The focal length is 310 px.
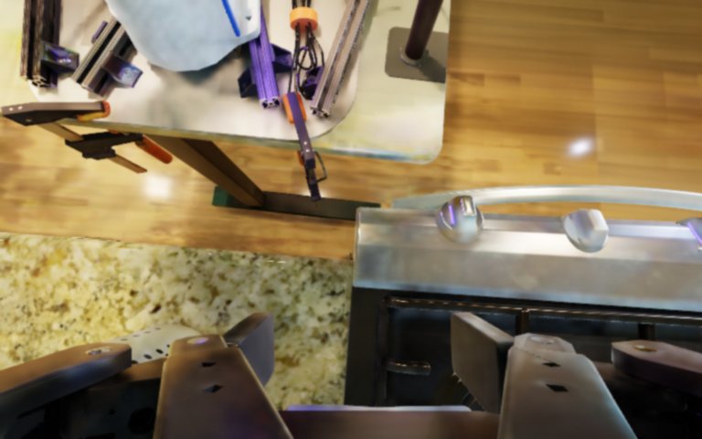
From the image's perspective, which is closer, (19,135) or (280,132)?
(280,132)

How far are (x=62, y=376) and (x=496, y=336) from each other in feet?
0.314

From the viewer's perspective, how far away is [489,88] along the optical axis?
1359 mm

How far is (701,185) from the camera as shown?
1309 mm

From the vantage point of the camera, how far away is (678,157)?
132.6 centimetres

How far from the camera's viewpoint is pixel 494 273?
0.318 metres

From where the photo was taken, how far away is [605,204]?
4.224 feet

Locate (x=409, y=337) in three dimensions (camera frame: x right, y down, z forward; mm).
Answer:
(64, 129, 343)

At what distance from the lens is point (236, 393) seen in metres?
0.037

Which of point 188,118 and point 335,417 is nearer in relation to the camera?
point 335,417

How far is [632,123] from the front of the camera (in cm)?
134.6

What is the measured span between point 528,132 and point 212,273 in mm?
1418

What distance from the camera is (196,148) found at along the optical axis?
2.116ft

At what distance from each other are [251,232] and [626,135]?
5.364 ft

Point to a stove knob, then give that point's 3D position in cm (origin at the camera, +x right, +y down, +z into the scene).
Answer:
(456, 217), at (10.8, -0.2, 31.7)

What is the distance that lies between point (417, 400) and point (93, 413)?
0.336 meters

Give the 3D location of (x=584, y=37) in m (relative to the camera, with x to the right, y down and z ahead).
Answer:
(1.056, -0.820, 1.407)

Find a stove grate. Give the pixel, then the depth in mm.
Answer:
(646, 332), 314 mm

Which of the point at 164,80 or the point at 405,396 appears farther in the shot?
the point at 164,80
